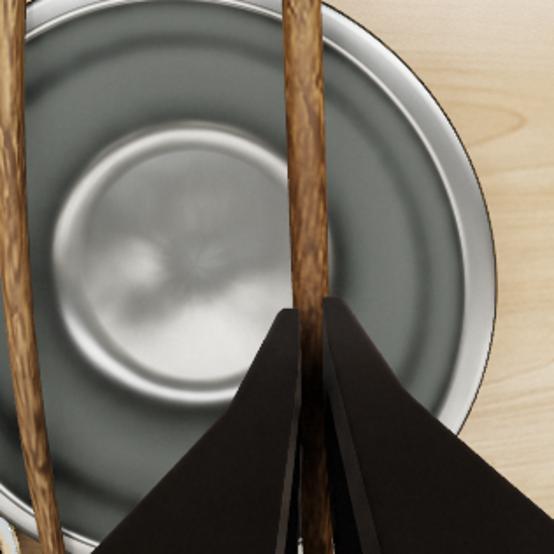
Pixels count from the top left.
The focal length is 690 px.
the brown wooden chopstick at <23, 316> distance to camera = 13.4 cm
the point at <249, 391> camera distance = 8.4 cm
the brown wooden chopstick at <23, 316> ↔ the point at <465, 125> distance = 12.6 cm
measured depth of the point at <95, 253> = 18.5 cm
